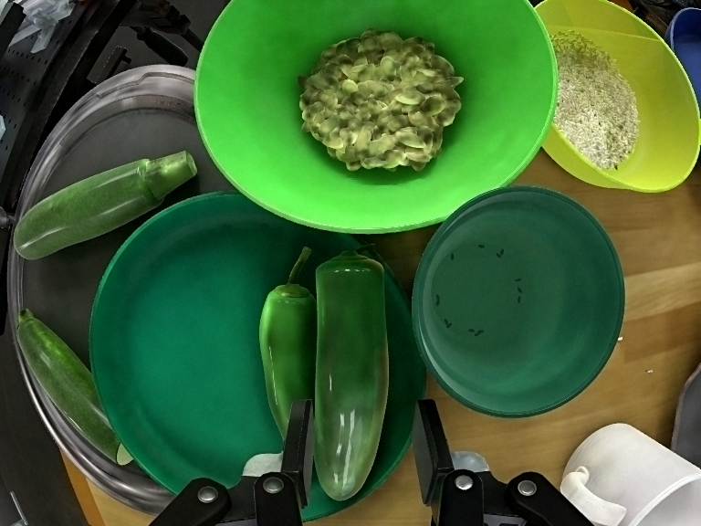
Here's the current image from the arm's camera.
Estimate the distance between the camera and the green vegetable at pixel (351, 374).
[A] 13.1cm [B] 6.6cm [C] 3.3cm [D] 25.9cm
A
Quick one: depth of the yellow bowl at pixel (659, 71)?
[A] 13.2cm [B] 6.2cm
A
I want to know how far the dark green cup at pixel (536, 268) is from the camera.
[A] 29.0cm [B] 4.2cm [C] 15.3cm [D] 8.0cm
C
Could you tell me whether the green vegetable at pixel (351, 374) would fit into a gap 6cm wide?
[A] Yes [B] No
A
